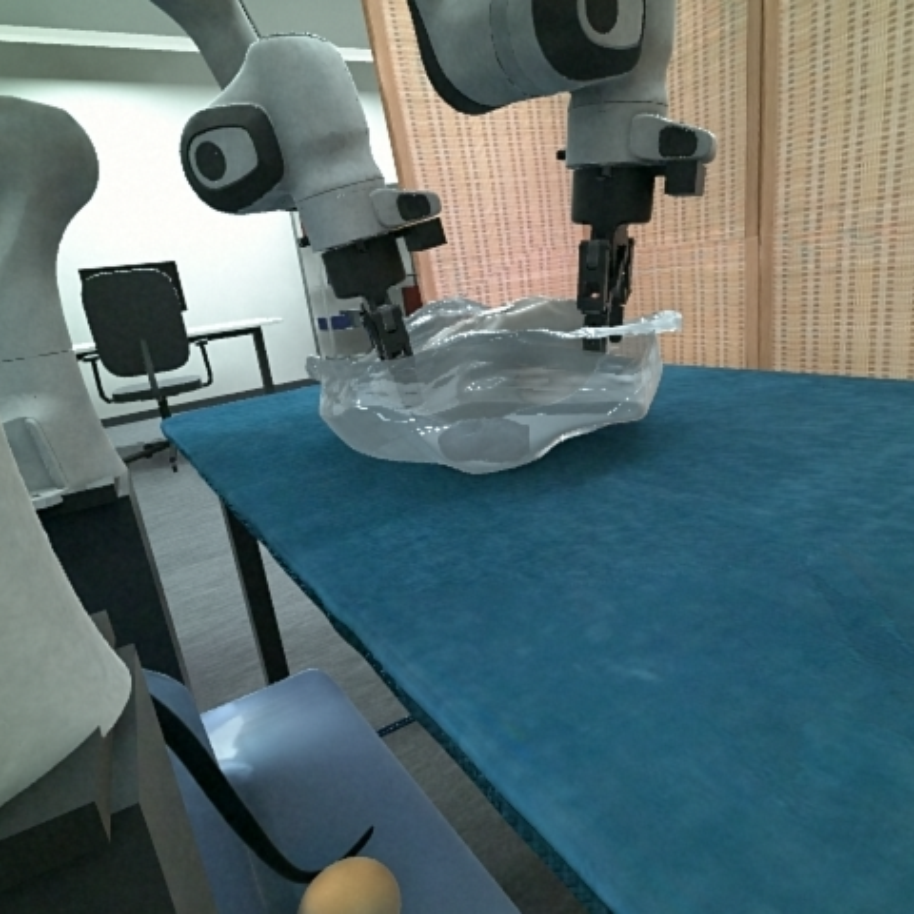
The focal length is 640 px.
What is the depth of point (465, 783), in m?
1.151
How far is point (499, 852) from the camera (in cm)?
100.6
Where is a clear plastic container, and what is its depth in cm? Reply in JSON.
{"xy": [522, 402], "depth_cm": 52.7}
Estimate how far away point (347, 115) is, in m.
0.559
